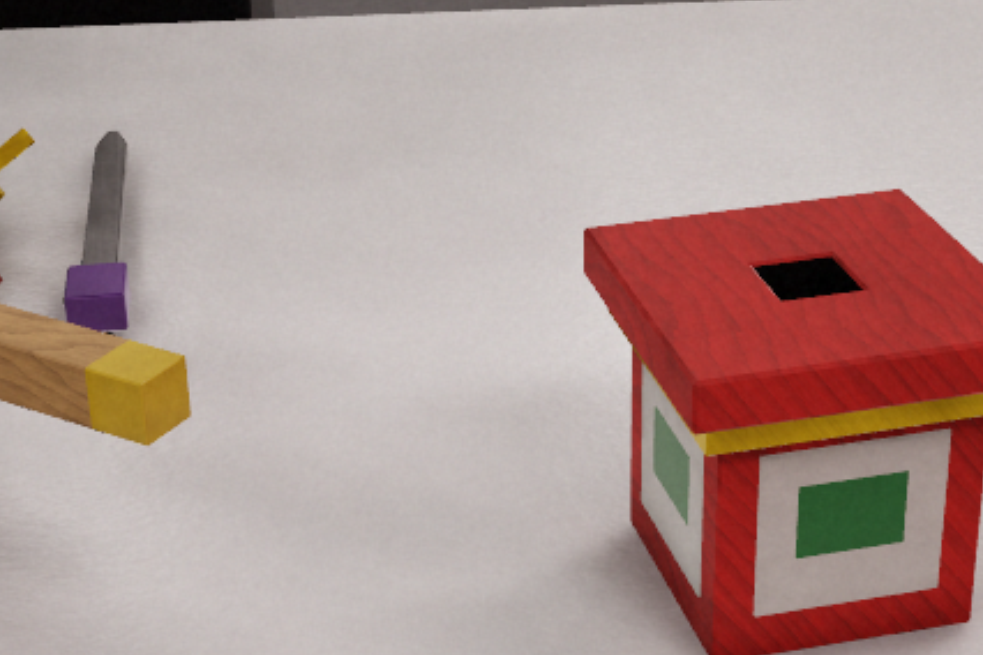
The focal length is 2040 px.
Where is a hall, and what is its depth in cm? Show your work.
Position in the image: (857, 312)
Edges: (804, 201), (876, 636)
Size in the image = √((876 - 804)² + (636 - 201)²) = 441 px
Physical size ≈ 9.0 cm
Distance = focal length × physical size / size in the image = 2040 × 9.0 / 441 = 41.6 cm
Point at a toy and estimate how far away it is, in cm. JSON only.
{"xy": [98, 268], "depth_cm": 54.6}
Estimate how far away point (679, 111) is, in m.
0.66
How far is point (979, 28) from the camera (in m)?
0.72
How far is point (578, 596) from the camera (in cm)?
42.1
